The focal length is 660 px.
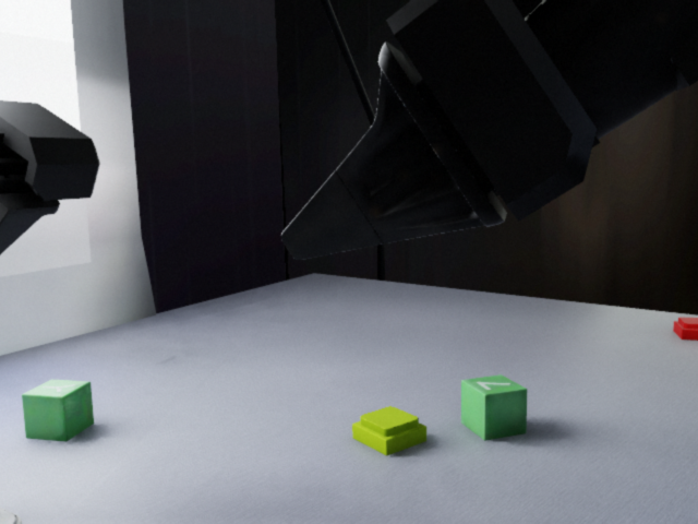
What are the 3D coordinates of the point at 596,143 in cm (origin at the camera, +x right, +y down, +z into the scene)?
(8.2, -3.9, 22.1)

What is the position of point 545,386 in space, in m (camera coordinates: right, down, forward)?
(0.143, 0.091, 0.484)

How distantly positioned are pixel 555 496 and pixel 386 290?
1.718 ft

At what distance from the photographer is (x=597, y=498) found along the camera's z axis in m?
0.326

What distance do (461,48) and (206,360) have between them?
0.447 meters

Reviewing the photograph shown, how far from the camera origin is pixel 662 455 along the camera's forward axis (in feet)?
1.217

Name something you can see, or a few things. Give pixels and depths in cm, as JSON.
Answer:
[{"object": "green cube", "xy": [59, 412], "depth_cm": 39.8}, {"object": "red brick", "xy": [681, 328], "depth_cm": 60.3}, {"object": "lime green brick", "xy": [374, 431], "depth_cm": 38.6}]

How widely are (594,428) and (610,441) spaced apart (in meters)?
0.019

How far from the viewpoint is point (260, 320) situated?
70.0 centimetres

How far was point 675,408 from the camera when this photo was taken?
438mm

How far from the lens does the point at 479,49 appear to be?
16.0 centimetres

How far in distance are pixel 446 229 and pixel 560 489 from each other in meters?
0.200

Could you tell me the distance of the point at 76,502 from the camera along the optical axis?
32.9 centimetres

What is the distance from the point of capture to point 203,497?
0.333m

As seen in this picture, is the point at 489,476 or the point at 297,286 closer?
the point at 489,476

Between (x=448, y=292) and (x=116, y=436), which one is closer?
(x=116, y=436)

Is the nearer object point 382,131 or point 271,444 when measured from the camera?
point 382,131

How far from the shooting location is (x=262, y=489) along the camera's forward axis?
1.114ft
